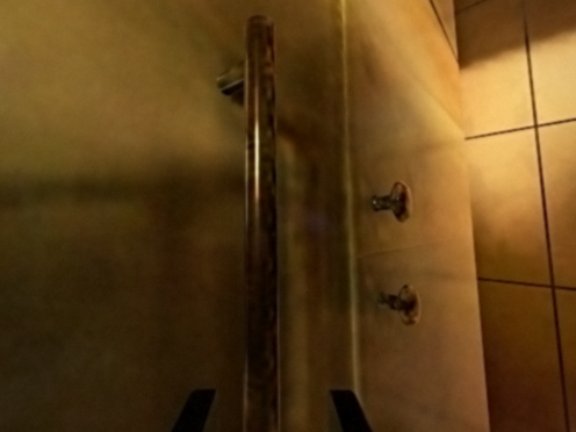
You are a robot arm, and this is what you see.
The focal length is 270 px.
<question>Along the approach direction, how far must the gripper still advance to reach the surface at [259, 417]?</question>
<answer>Still 0.013 m.</answer>
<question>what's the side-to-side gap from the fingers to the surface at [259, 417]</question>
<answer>Close to 0.004 m left.</answer>
